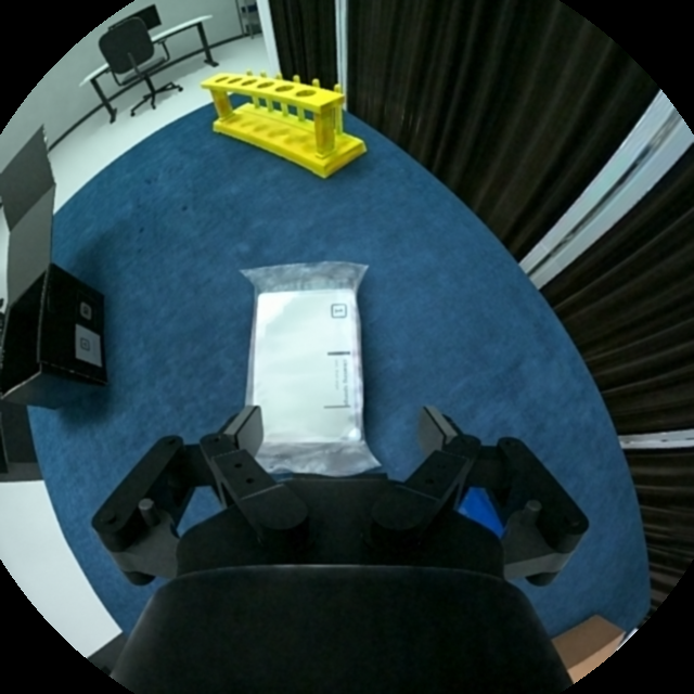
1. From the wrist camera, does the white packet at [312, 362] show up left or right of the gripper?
Left
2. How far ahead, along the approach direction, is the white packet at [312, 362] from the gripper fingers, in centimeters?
About 2.9cm
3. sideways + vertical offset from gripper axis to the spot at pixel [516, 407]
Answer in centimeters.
14.5cm to the right, 1.8cm down
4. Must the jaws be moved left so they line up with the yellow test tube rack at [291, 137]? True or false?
True
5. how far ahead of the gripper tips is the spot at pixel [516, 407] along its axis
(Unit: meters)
About 0.043m
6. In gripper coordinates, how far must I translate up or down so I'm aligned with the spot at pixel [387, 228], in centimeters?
13.2cm up
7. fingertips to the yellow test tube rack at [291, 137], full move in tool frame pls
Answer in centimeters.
6.0cm to the left, 26.6cm up, 16.4cm forward
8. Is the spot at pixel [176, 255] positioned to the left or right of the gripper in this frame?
Left
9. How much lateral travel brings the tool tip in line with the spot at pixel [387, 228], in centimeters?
4.3cm to the right
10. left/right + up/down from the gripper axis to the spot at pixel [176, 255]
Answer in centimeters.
16.8cm to the left, 11.6cm up
